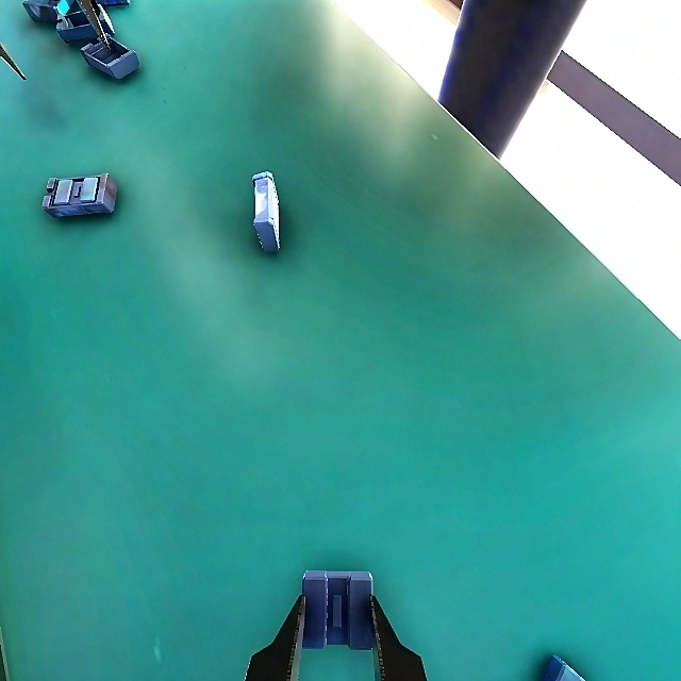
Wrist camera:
the small rectangular block at (84, 190) in-plane TCP correction:
0.193 m to the left, 0.223 m up
